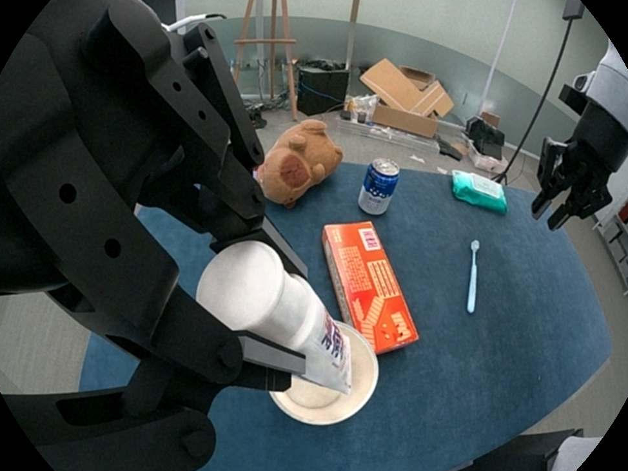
1. Can you tell if the toothpaste tube near x=335, y=354 is closer to the camera than the brown toy near x=311, y=152? Reply YES or NO.
YES
2. Can you tell if pixel x=353, y=305 is closer to the camera than the orange box near x=355, y=245? Reply YES or NO.
YES
3. Can you tell if the toothbrush near x=472, y=276 is closer to the camera than pixel x=89, y=370? Reply YES or NO.
NO
4. Can you tell if pixel x=376, y=427 is closer to the camera than pixel x=411, y=274? Reply YES or NO.
YES
5. Can you tell if pixel x=282, y=163 is closer to the camera than pixel x=332, y=394? Reply YES or NO.
NO
6. What's the depth to pixel x=396, y=262 (centimeters)?
Pixel x=396, y=262 has a depth from the camera of 44.0 centimetres.
7. Can you estimate how far pixel x=353, y=305 is from the brown toy near x=311, y=152 (centimeters)?
Between the brown toy near x=311, y=152 and pixel x=353, y=305, the distance is 30.6 centimetres.
